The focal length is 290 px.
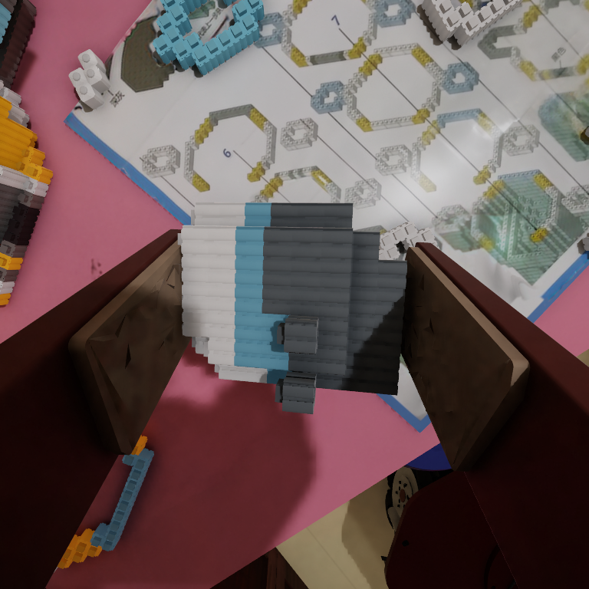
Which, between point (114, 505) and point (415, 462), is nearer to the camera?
point (114, 505)

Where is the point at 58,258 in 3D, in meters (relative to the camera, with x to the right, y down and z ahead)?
(-0.107, -0.017, 0.133)

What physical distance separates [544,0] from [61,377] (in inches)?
8.16

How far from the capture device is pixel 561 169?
0.430ft

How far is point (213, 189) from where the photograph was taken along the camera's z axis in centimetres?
12.8

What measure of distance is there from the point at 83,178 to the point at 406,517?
0.697m

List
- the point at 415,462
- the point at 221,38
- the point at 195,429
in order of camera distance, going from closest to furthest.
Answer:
the point at 221,38
the point at 195,429
the point at 415,462

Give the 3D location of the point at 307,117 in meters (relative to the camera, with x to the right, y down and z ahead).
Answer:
(0.005, -0.076, 0.126)

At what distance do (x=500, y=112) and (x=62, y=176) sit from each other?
194mm

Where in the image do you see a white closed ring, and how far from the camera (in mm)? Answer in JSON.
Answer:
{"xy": [463, 23], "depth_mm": 117}

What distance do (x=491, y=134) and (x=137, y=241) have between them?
16.5 centimetres

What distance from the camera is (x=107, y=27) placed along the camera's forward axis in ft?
0.399

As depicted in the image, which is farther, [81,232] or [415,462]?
[415,462]

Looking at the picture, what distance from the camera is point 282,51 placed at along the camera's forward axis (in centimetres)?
12.2

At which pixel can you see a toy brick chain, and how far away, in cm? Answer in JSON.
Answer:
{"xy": [218, 47], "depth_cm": 11.6}

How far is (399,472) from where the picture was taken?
0.722 metres

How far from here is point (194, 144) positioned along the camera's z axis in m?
0.126

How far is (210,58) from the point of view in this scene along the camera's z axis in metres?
0.117

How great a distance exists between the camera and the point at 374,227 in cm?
13.2
